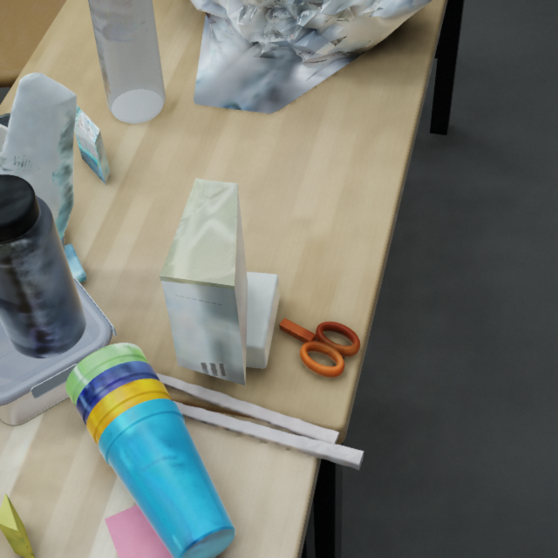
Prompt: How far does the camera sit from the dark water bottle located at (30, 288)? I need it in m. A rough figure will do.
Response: The estimated depth of the dark water bottle located at (30, 288) from the camera is 0.9 m.

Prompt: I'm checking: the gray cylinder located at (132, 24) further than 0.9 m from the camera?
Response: yep

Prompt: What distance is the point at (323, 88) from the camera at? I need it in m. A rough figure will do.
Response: The distance between the lens and the point at (323, 88) is 1.4 m.

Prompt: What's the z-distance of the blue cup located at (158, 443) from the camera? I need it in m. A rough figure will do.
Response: Seen from the camera, the blue cup located at (158, 443) lies at a depth of 1.0 m.

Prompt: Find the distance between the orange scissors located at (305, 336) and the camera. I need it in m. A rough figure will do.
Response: The distance between the camera and the orange scissors located at (305, 336) comes out to 1.1 m.

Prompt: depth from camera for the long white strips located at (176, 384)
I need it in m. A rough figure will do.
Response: The range from the camera to the long white strips located at (176, 384) is 1.1 m.

